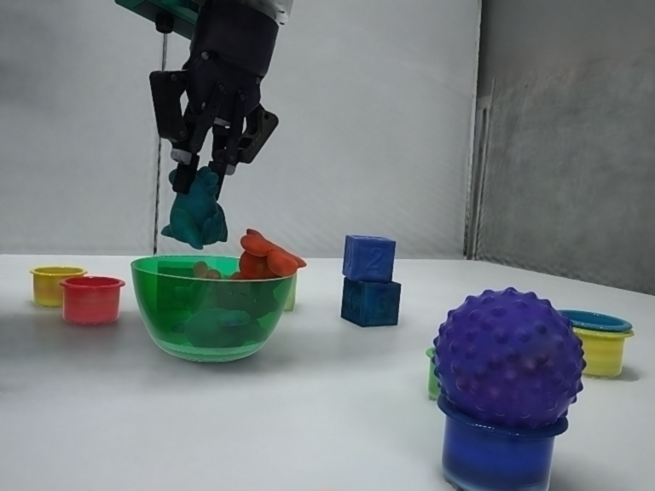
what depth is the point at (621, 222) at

1.271 m.

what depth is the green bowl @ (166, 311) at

0.482 m.

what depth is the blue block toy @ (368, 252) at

0.716 m.

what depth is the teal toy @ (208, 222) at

0.524 m.

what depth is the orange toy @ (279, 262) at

0.504 m.

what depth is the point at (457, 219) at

1.599 m.

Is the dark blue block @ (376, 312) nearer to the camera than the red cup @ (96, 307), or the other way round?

The red cup.

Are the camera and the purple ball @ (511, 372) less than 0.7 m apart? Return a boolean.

True

